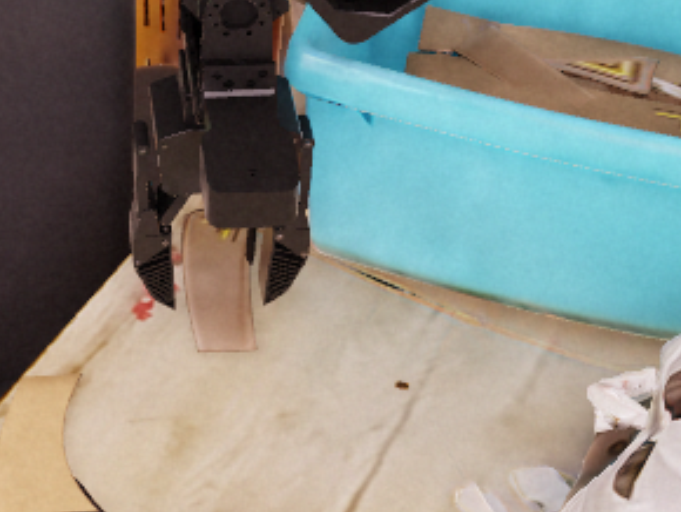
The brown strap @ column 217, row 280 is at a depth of 4.1 feet.
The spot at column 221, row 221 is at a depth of 3.4 feet.
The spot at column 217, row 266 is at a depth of 4.1 feet.
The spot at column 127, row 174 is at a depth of 4.8 feet.
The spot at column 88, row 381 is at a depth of 3.9 feet.
